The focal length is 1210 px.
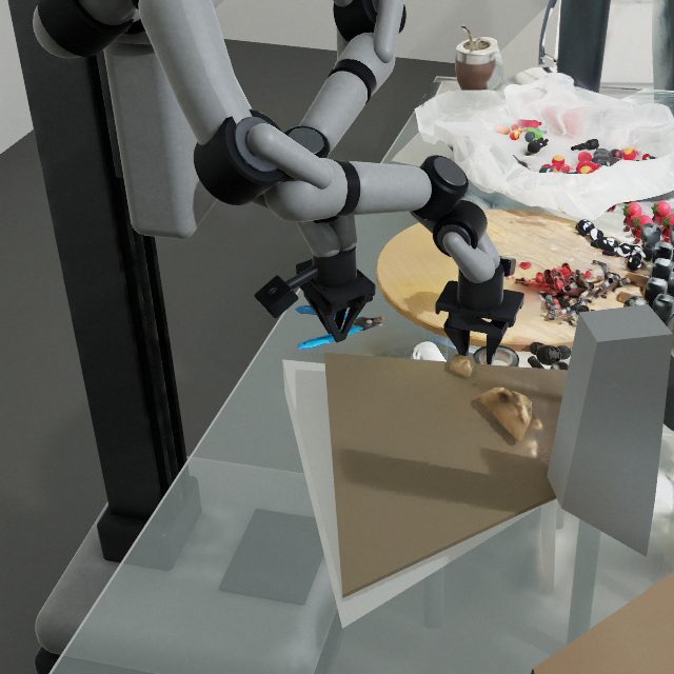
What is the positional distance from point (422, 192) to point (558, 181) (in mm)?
586

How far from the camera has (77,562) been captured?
207.2cm

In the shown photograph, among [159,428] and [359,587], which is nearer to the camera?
[359,587]

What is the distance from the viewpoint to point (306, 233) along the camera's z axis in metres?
1.515

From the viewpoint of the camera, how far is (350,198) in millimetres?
1344

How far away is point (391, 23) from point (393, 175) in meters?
0.335

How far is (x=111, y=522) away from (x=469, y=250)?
34.69 inches

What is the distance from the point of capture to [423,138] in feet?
7.021

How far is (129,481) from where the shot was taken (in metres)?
1.983

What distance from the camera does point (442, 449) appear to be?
4.336 feet

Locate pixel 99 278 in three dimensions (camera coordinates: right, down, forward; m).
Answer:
(-0.345, -0.085, 1.755)

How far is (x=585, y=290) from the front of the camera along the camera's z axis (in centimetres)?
171.2

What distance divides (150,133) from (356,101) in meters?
0.272

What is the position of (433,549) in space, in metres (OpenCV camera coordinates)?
(0.095, 0.210, 1.196)

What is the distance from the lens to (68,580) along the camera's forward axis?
2037mm

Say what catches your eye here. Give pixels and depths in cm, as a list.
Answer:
- brown mate gourd (477, 63): 222.8 cm

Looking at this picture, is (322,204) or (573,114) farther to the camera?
(573,114)

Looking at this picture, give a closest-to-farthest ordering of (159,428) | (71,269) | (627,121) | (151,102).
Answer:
(151,102) → (71,269) → (159,428) → (627,121)
